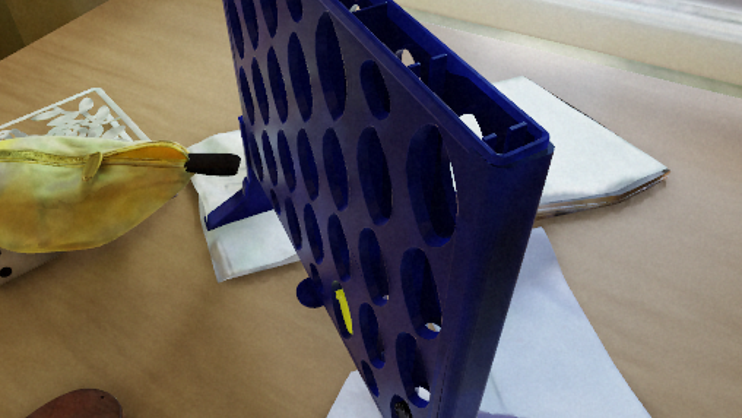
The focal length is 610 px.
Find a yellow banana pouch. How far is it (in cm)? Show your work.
Location: (88, 198)
Endpoints: (70, 135), (70, 249)
Apparent span = 249 - 135 = 114 px
Physical span: about 8.7 cm
Distance from the camera = focal length * physical span / apparent span = 610 * 8.7 / 114 = 46.6 cm
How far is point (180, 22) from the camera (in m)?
0.73
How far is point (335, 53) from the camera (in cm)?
23.4
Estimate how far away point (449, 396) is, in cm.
20.9
